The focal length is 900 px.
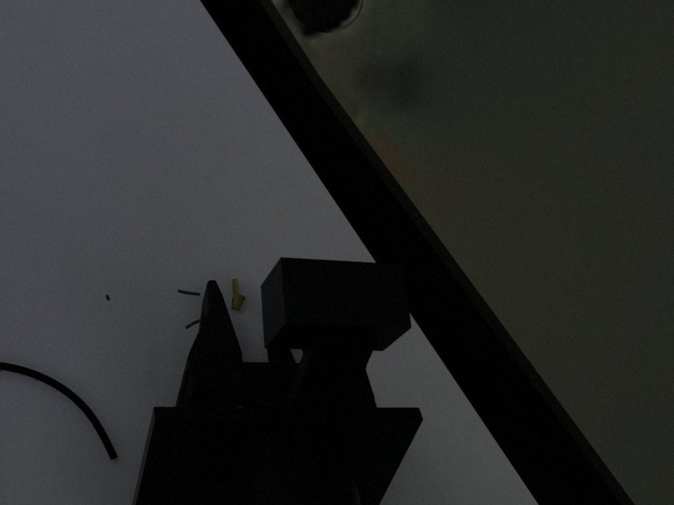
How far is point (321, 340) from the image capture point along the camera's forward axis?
28.1 centimetres

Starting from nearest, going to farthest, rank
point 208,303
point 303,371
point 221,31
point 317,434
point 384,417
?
point 303,371, point 317,434, point 384,417, point 208,303, point 221,31

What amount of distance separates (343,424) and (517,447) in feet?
2.291

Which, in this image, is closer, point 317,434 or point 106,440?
point 317,434

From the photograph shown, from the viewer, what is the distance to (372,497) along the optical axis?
37.6 centimetres

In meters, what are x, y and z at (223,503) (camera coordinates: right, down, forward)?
(-0.040, 0.088, 0.318)

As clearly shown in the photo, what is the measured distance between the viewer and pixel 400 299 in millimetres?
292

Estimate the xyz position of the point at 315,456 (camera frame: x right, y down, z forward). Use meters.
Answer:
(-0.008, 0.073, 0.325)

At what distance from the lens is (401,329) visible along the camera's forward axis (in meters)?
0.289

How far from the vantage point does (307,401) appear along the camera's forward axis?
0.300 meters

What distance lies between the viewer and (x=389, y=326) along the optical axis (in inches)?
11.28

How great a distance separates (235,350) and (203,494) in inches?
2.15

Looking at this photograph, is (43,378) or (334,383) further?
(43,378)

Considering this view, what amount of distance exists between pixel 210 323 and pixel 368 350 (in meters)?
0.100

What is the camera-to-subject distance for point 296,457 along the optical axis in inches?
12.66

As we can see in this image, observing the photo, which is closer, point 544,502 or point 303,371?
point 303,371

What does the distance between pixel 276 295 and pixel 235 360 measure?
0.222 feet

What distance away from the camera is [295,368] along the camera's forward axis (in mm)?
350

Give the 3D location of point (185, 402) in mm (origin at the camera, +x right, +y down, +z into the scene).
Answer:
(-58, 57, 345)

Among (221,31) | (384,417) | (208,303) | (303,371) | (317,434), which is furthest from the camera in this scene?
(221,31)

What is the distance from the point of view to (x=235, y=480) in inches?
12.58

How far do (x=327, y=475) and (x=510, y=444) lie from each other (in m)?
0.742
